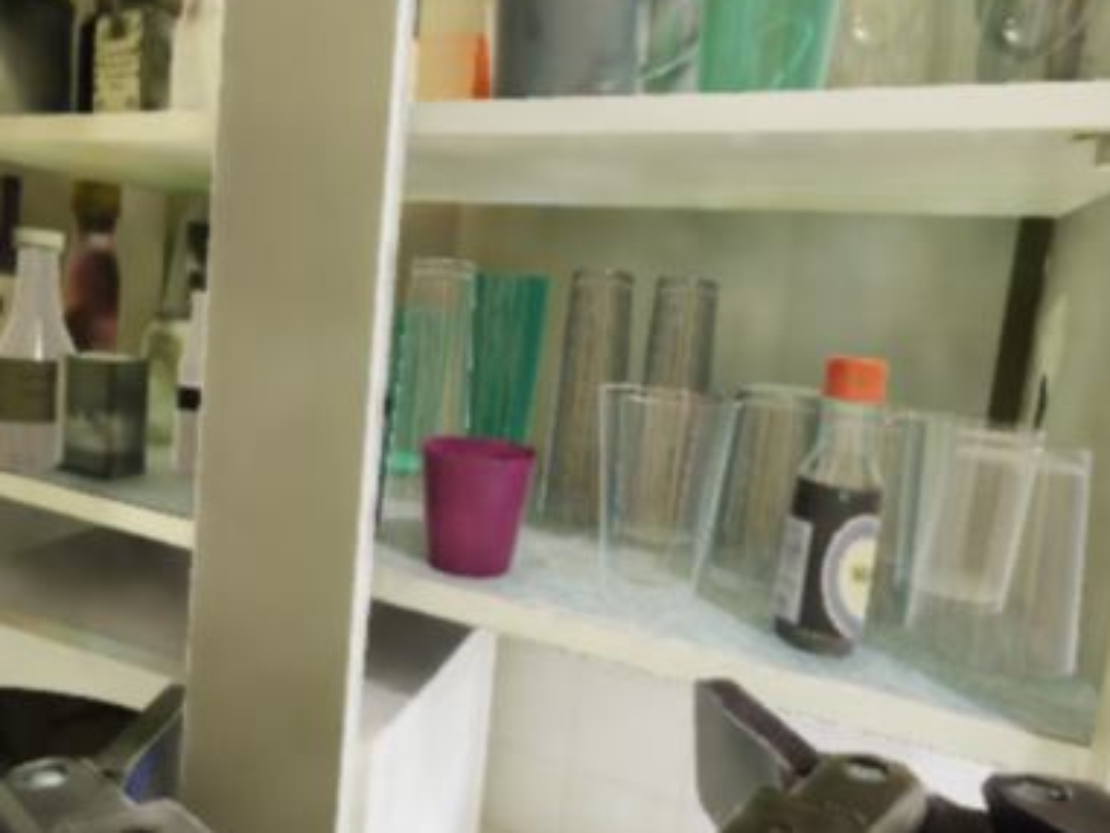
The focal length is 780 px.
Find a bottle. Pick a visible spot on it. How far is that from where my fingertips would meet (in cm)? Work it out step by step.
Where the fingertips would meet: at (452, 710), depth ≈ 15.5 cm
Bottle: at (13, 415), depth ≈ 67.6 cm
Ahead = object depth - fingertip depth = 67.6 - 15.5 = 52.1 cm
Right of the fingertips ≈ -37.5 cm
Down from the fingertips ≈ -3.6 cm
Straight-line distance = √(ahead² + right² + down²) = √(52.1² + (-37.5)² + (-3.6)²) = 64.3 cm
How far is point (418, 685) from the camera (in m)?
0.564
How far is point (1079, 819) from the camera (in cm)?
8.5
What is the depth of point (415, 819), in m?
0.582
